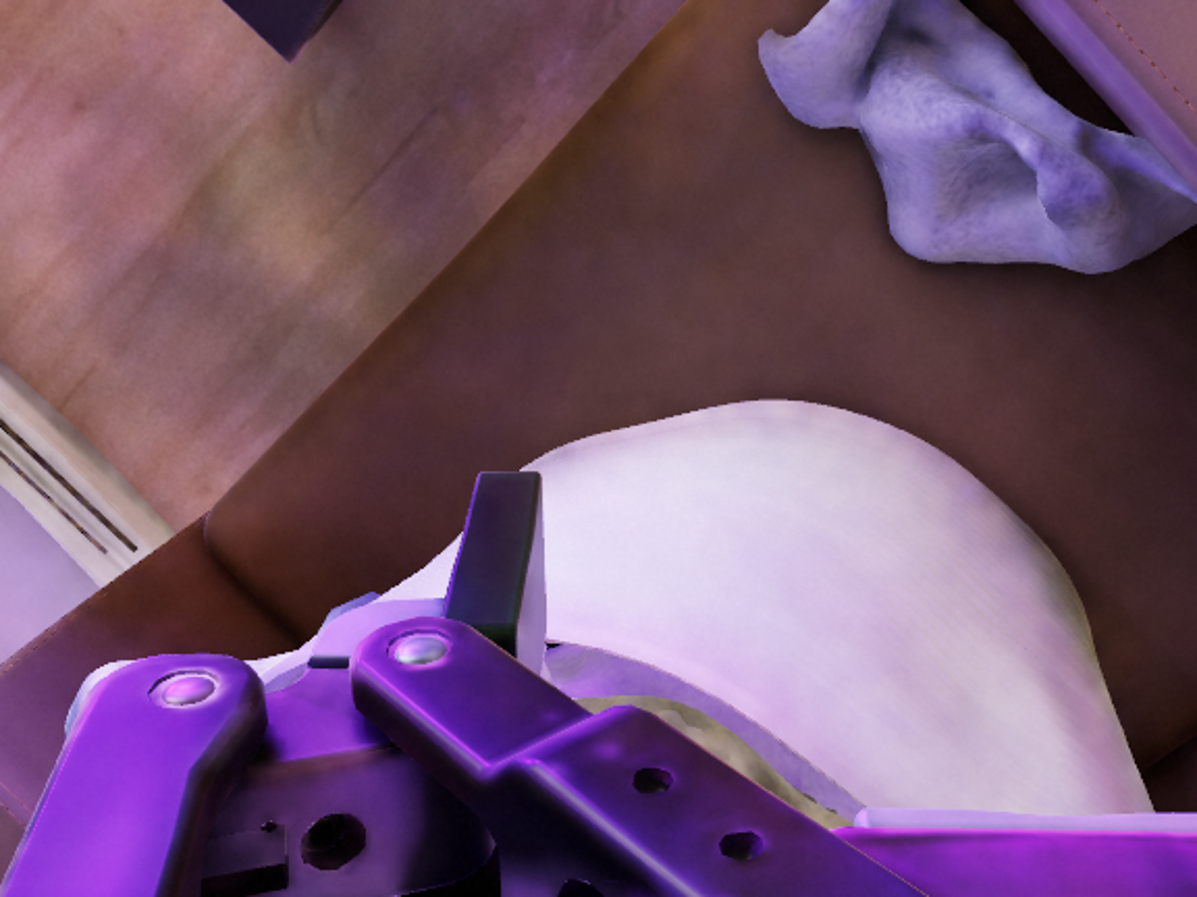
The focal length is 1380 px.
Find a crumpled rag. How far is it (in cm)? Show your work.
Location: (1006, 138)
Edge pixels: (802, 29), (1121, 267)
Apparent span = √((1121 − 802)² + (267 − 29)²) = 398 px
Actual span ≈ 19.0 cm
Distance = focal length × actual span ÷ apparent span = 1380 × 19.0 ÷ 398 = 65.9 cm
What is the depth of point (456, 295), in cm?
77.9
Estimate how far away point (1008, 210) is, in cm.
66.5
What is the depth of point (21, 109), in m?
1.274
